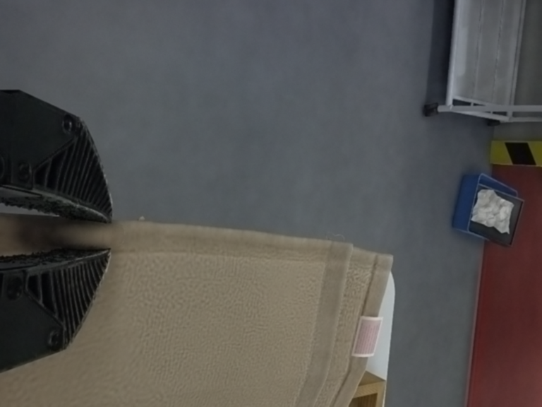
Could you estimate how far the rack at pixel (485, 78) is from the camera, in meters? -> 1.752 m
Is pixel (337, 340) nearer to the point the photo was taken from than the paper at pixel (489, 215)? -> Yes
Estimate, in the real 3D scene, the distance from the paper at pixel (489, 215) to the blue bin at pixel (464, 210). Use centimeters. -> 9.6 cm
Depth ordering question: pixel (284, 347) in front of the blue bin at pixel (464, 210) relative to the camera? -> Yes
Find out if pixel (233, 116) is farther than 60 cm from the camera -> Yes
